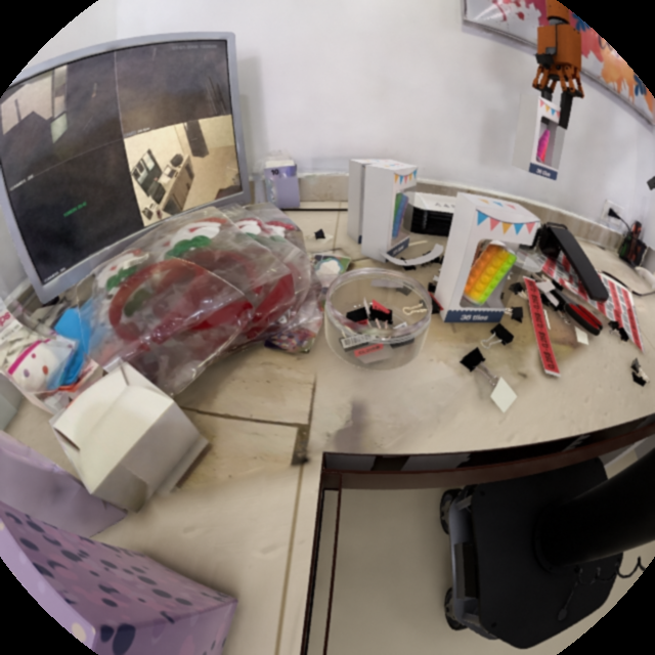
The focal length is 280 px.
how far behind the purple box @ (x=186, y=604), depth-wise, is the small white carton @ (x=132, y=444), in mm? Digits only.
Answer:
62
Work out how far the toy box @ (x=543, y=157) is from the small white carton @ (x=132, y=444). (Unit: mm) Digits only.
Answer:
618
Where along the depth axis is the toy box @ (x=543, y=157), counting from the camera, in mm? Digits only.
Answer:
293
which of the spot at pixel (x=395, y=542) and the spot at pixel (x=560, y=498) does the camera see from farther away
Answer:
spot at pixel (x=395, y=542)
